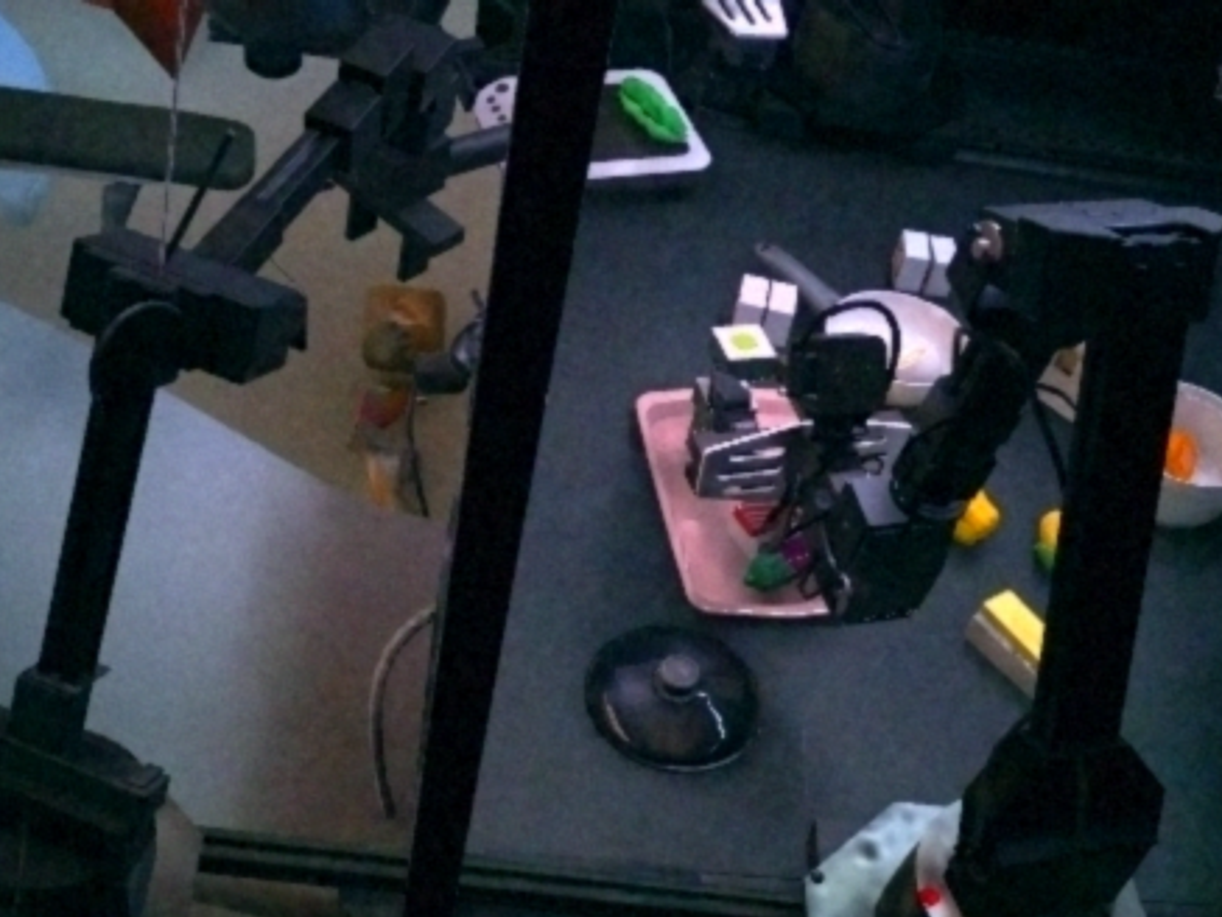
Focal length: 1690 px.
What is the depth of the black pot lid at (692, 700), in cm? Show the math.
Real size ≈ 11.8 cm
Edge pixels: (584, 700), (762, 700)
Size in the image = 762 − 584 = 178 px
Distance from the camera = focal length × real size ÷ size in the image = 1690 × 11.8 ÷ 178 = 112.0 cm
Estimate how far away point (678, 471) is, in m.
1.246
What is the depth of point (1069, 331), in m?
0.836
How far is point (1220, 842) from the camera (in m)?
1.093
